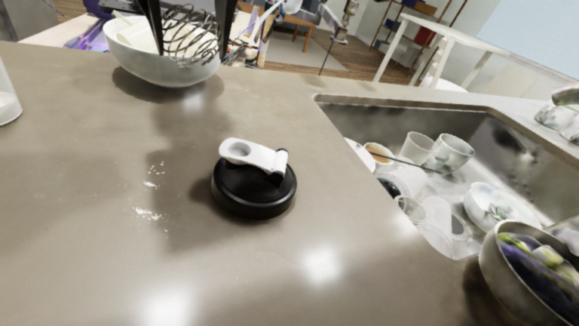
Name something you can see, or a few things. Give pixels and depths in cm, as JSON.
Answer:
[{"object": "wire whisk ball", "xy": [168, 10], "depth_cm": 20.2}, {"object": "black shaker lid", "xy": [255, 182], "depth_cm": 25.1}, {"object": "translucent cup", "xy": [415, 149], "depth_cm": 70.0}]

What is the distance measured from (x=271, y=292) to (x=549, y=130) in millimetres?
1068

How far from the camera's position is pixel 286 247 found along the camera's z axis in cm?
24.3

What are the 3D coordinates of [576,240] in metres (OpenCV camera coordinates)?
(0.314, 0.084, 0.271)

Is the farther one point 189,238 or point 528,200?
point 528,200

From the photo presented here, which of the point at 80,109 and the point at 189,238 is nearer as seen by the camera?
the point at 189,238

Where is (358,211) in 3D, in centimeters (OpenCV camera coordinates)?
(8.5, 6.0, 30.4)

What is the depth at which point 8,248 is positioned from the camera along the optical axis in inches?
7.18

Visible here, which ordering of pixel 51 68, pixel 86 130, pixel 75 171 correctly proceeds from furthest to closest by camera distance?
1. pixel 51 68
2. pixel 86 130
3. pixel 75 171

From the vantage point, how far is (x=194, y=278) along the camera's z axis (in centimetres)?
20.0

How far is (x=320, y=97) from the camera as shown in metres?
0.55

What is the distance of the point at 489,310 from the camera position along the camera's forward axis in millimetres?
249

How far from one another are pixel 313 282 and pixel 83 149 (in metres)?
0.28

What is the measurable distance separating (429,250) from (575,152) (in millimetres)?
778

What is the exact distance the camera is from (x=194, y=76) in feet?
1.21

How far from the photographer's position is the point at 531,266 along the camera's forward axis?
0.25 meters

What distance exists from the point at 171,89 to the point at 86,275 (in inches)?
11.76

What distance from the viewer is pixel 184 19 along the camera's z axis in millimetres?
189
